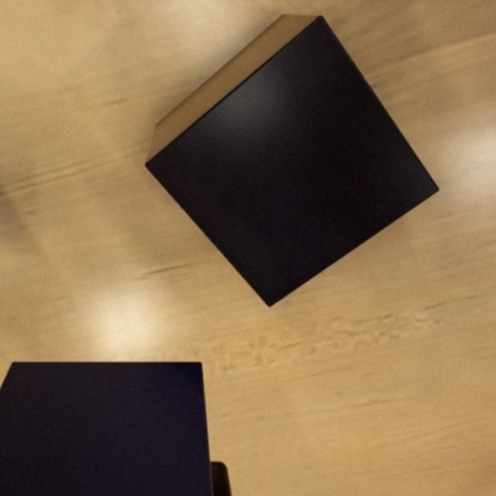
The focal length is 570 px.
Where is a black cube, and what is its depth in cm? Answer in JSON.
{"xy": [310, 173], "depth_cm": 17.6}
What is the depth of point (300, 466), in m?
0.32
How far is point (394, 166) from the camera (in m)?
0.17
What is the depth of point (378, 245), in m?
0.26
